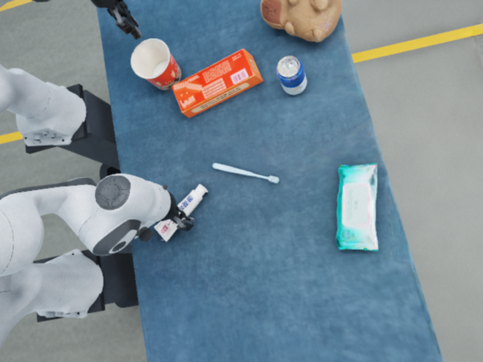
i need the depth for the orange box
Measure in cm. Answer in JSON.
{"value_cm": 112.9}
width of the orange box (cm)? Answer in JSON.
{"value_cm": 9.9}
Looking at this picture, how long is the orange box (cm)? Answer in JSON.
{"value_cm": 23.5}
